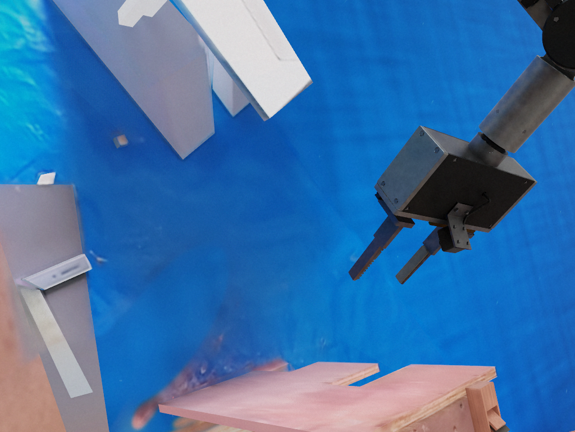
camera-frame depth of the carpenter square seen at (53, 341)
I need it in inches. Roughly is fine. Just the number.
42
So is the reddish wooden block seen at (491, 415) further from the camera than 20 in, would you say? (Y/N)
Y.
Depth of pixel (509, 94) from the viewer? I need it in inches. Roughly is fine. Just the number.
20
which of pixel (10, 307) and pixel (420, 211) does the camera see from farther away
pixel (10, 307)
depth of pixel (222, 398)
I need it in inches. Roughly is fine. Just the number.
44
